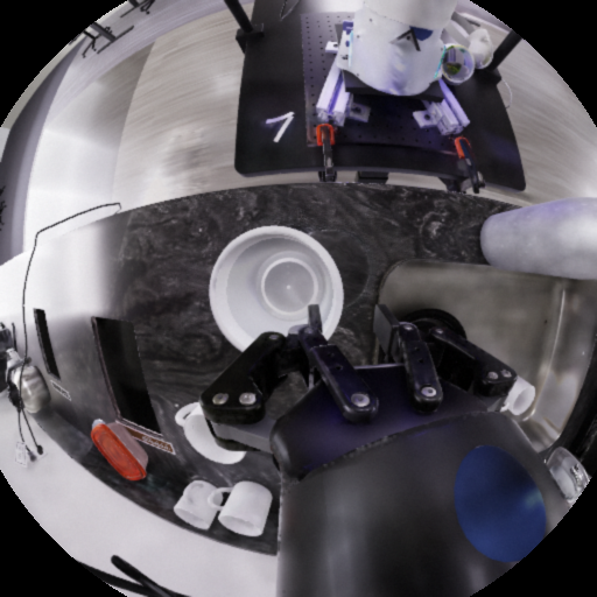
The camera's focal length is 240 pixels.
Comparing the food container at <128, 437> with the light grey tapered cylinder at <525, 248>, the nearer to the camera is the light grey tapered cylinder.
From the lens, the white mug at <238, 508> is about 26.8 centimetres away.
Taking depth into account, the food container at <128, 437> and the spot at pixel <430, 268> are 69.9 centimetres apart.
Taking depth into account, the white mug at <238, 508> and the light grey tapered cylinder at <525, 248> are 50.9 centimetres apart.
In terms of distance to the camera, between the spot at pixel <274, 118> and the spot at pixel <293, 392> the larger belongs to the spot at pixel <274, 118>.
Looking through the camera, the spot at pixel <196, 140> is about 109.5 centimetres away.
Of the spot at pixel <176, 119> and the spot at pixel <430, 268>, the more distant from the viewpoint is the spot at pixel <176, 119>.
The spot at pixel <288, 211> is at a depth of 25.8 centimetres.
